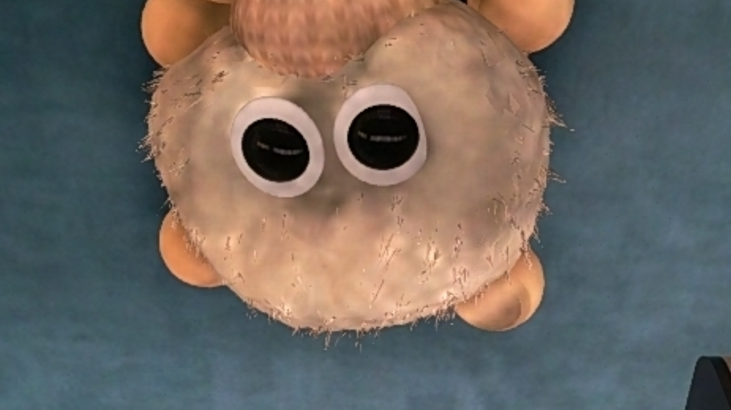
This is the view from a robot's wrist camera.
Query: In the actual world, the plush keychain at (318, 208) is how far from the spot at (141, 409)?
Result: Approx. 99 mm
Query: Quick one: the spot at (141, 409) or the plush keychain at (318, 208), which is farther out from the camera?
Result: The spot at (141, 409)
Query: ok so the spot at (242, 123) and the spot at (725, 109), which one is further away from the camera in this shot
Result: The spot at (725, 109)
Query: Is the spot at (457, 156) nearer than 300 mm to the camera or not? (Y/N)
Result: Y
Query: So how far away from us is the spot at (352, 18) in this picture?
Result: Approx. 136 mm
Query: Now find how far the spot at (457, 156) is from the spot at (725, 109).
Result: Approx. 63 mm
Query: From where this photo was taken, how far away is the spot at (243, 401)?
Result: Approx. 223 mm
